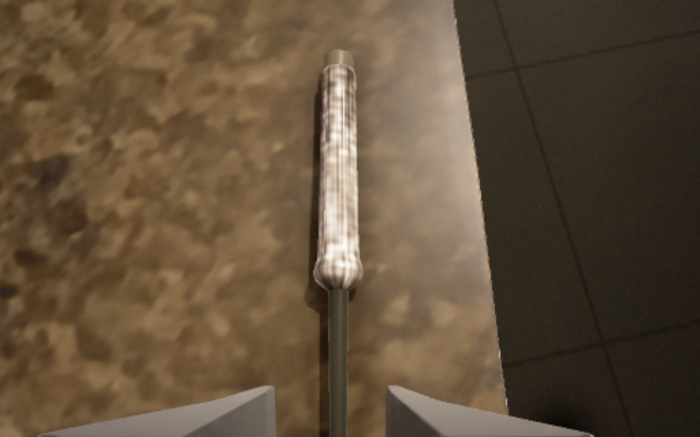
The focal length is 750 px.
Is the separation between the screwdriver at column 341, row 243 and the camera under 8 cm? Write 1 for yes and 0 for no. 0
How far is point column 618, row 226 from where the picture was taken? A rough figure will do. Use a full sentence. The range from the camera to point column 618, row 226 is 115 cm.
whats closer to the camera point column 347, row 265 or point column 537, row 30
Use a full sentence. The nearer to the camera, of point column 347, row 265 and point column 537, row 30, is point column 347, row 265.
